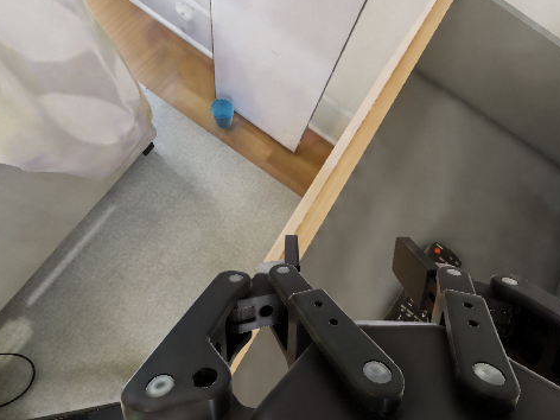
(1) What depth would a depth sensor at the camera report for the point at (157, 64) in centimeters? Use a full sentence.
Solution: Measured from the camera, the point at (157, 64) is 106.0 cm away.
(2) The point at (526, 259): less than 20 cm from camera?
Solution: no
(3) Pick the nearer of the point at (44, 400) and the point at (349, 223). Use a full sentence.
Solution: Of the two, the point at (44, 400) and the point at (349, 223), the one nearest the camera is the point at (349, 223).
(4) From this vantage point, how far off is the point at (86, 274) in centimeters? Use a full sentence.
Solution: The depth of the point at (86, 274) is 86.7 cm.
